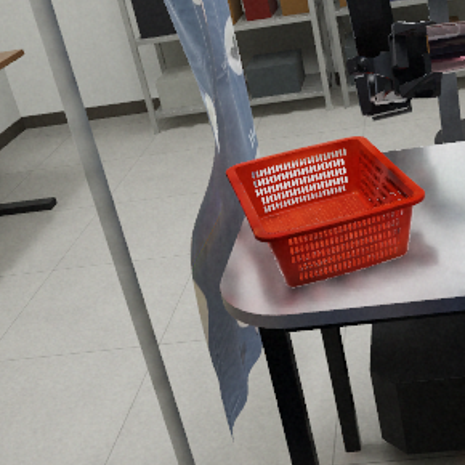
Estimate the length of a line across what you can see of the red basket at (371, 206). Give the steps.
True size ≈ 26.6 cm
Edges: (252, 230), (415, 183)
Size in the image = √((415 - 252)² + (230 - 183)²) = 170 px
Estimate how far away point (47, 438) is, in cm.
218.0
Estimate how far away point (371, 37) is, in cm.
161.5
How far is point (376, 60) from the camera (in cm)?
127.8
